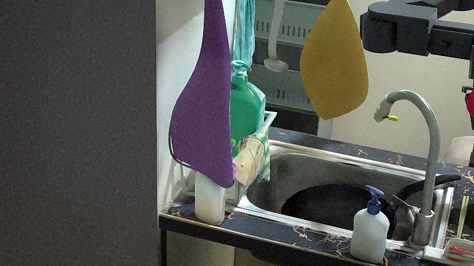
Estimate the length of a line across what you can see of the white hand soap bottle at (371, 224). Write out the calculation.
Real size ≈ 7.6 cm
Edges: (353, 221), (388, 227)
Size in the image = √((388 - 353)² + (227 - 221)²) = 36 px
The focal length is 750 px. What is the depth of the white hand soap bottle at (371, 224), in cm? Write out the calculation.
Depth = focal length × real size / size in the image = 750 × 7.6 / 36 = 158.3 cm
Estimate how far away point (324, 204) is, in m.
2.060
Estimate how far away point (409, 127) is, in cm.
344.4
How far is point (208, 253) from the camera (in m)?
2.155
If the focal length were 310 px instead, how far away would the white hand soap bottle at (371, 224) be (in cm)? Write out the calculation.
Depth = focal length × real size / size in the image = 310 × 7.6 / 36 = 65.4 cm
